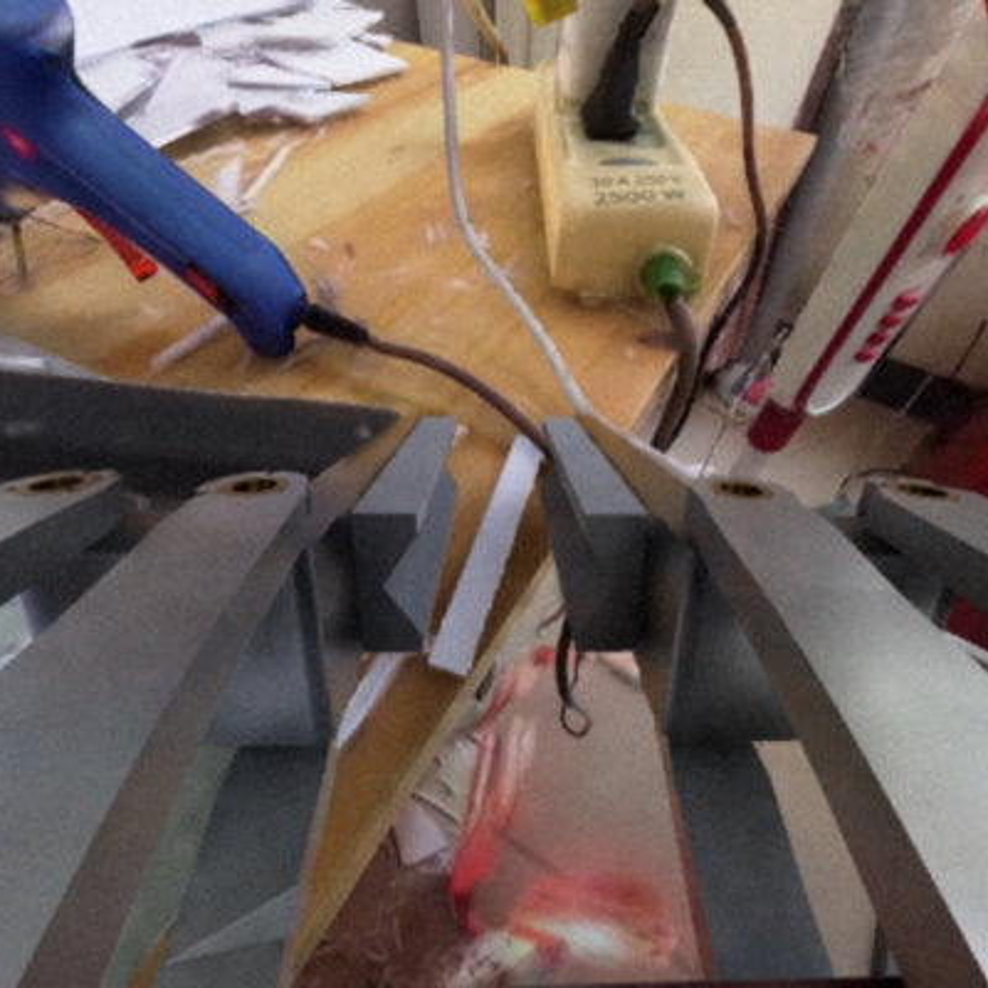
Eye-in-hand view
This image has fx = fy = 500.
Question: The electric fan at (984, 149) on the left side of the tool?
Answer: no

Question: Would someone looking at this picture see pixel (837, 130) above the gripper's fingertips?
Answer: Yes.

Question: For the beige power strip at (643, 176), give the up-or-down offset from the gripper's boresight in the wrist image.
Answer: About 76 mm up.

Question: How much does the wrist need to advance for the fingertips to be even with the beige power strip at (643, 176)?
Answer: About 78 mm along the axis.

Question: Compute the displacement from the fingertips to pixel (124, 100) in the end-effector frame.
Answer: Move 181 mm to the left, 132 mm up and 185 mm forward.

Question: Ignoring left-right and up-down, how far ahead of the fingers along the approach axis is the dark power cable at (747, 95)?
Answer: Roughly 105 mm.

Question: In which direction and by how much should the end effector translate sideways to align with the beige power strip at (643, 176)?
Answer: 49 mm to the right or so.

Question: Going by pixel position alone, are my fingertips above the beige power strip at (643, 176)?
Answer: No.

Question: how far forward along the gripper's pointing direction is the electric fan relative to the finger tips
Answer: 243 mm forward.

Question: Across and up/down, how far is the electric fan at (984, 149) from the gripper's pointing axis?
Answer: The in-plane displacement from the gripper axis to the electric fan at (984, 149) amounts to 303 mm to the right and 131 mm up.

